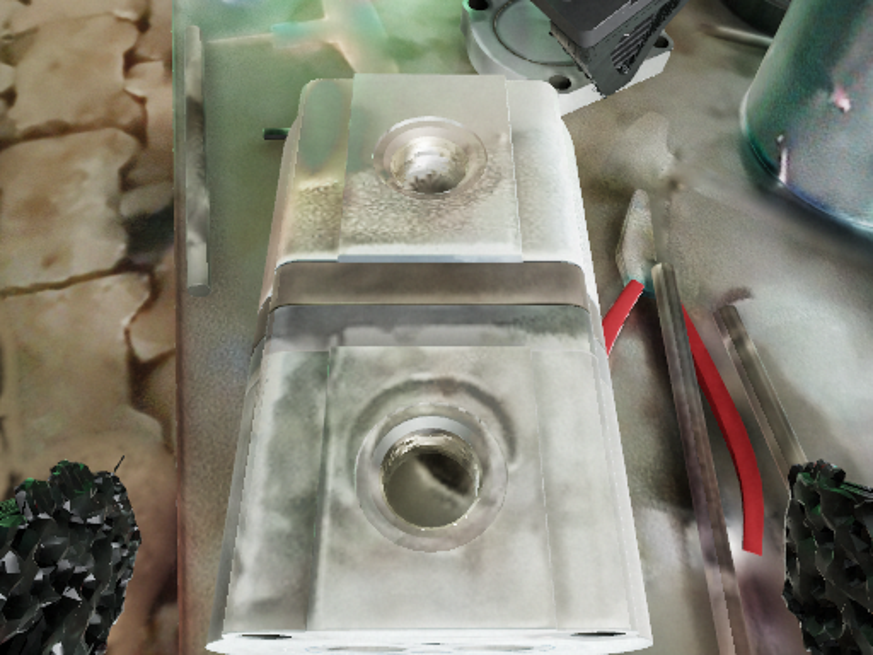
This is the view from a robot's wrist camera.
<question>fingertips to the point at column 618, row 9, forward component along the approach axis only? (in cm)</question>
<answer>Still 17.0 cm.</answer>
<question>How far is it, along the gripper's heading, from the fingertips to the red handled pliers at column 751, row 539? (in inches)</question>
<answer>Roughly 3.6 in.</answer>
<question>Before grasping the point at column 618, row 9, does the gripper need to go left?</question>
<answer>Nope</answer>
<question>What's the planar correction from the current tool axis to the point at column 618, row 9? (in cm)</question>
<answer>It's 6.0 cm to the right and 7.9 cm up in the gripper's frame.</answer>
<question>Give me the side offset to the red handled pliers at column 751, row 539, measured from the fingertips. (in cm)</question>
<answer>I'd say 9.8 cm to the right.</answer>
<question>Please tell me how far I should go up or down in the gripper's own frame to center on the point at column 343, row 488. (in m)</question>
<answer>You'd move 0.018 m down.</answer>
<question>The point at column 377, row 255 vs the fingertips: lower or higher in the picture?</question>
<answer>The point at column 377, row 255 is higher in the picture.</answer>
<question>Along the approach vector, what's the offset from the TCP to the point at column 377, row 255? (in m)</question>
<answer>Approx. 0.075 m.</answer>
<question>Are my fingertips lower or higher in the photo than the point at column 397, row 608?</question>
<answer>In the photo, the fingertips appear higher than the point at column 397, row 608.</answer>
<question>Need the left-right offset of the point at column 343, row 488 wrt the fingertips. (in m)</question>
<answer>Probably 0.021 m to the left.</answer>
